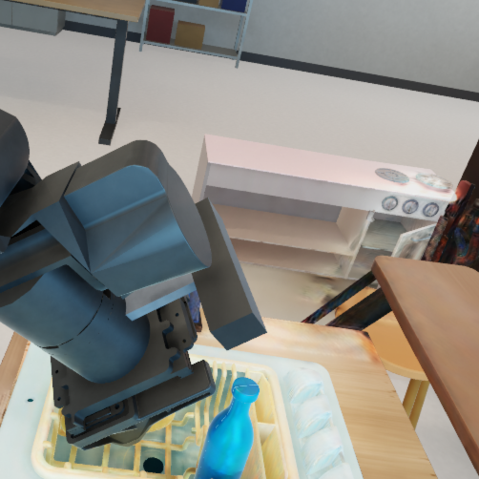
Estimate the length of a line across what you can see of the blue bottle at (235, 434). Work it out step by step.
True span: about 3.0 cm
Edge pixels: (209, 427), (253, 440)
Apparent span = sqrt((253 - 209)^2 + (440 - 427)^2) = 46 px
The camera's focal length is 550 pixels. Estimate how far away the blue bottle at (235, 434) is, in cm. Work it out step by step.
Depth = focal length * true span / apparent span = 550 * 3.0 / 46 = 35.9 cm
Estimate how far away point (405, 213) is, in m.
2.156
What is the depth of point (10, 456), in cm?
36.3
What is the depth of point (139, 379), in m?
0.333
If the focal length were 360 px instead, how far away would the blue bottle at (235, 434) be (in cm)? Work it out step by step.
Depth = focal length * true span / apparent span = 360 * 3.0 / 46 = 23.5 cm
